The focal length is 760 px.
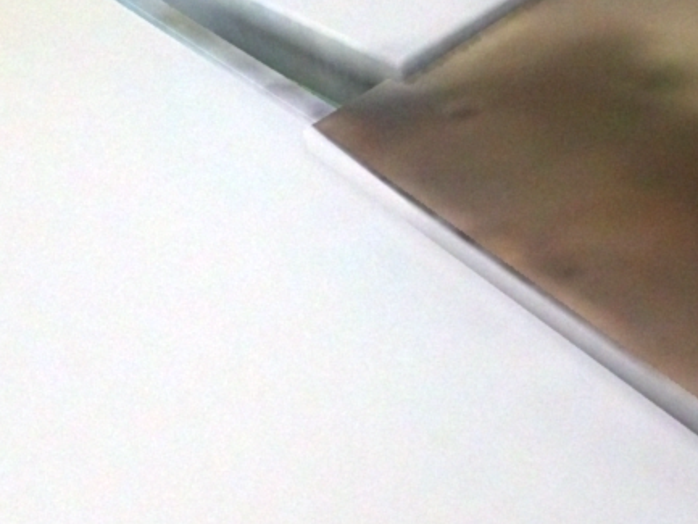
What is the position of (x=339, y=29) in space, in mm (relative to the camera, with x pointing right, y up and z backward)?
(-1, 100, -354)

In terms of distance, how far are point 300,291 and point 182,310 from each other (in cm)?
4.2

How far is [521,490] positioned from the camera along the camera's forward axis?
218mm

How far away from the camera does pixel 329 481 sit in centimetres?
23.2

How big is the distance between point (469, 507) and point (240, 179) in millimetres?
172

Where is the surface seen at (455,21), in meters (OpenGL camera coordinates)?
(0.049, 0.105, -0.347)

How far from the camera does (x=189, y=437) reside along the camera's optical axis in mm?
251

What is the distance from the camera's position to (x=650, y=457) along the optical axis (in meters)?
0.217

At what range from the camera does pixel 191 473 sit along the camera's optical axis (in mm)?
242

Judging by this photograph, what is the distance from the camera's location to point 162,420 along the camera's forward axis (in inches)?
10.13

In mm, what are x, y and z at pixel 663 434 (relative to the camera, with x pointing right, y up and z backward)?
(98, -54, -221)

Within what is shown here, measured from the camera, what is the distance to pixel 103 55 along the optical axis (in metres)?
0.405

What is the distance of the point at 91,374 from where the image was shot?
0.275 m

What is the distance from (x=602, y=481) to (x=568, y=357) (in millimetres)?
46

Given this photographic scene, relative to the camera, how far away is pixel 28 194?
34.3cm
